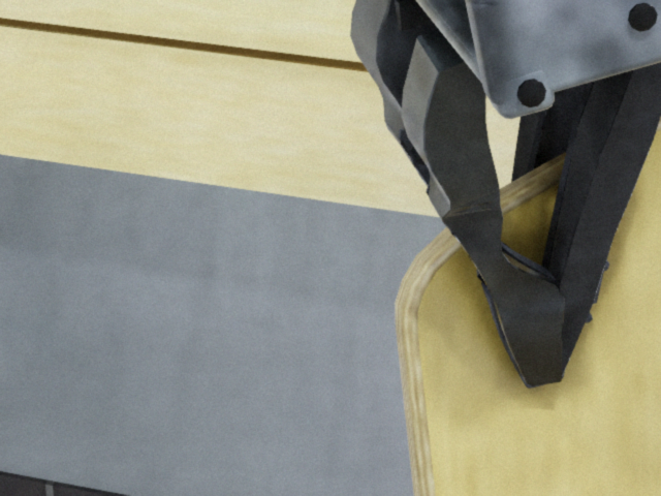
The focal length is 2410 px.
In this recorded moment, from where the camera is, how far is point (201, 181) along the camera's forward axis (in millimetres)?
889

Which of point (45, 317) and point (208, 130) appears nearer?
point (208, 130)

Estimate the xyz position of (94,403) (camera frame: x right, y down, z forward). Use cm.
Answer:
(-14.9, 9.8, 151.4)

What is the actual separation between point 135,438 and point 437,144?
3.508ft

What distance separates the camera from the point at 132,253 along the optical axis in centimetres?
145.1

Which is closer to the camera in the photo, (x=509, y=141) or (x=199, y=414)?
(x=509, y=141)

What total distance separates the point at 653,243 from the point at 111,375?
3.292 feet

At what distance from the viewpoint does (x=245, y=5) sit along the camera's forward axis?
84.6 cm

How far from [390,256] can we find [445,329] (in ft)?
2.880

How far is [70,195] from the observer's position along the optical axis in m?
1.447

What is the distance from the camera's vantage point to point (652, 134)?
47.9cm

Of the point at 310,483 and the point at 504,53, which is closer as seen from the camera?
the point at 504,53

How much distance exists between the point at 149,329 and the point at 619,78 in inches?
39.89

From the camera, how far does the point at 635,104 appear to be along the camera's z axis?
47.5 cm

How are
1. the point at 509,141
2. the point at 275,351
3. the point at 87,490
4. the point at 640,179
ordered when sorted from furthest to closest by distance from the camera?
the point at 87,490 → the point at 275,351 → the point at 509,141 → the point at 640,179

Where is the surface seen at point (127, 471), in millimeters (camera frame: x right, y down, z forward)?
(-129, 142, 1530)

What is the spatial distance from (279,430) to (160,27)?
0.642 metres

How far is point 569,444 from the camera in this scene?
20.78 inches

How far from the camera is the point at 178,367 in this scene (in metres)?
1.479

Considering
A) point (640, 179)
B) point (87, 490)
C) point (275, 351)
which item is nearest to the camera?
point (640, 179)

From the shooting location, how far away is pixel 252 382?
4.805 feet

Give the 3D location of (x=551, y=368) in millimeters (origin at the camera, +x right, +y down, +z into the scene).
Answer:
(47, 25, 510)

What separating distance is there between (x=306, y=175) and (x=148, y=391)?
64.2 cm
